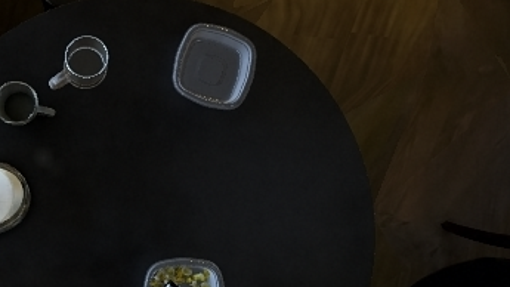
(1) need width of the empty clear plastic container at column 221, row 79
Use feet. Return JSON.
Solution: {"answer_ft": 0.6}
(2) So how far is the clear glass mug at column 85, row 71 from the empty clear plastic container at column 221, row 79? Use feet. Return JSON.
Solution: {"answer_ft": 1.0}
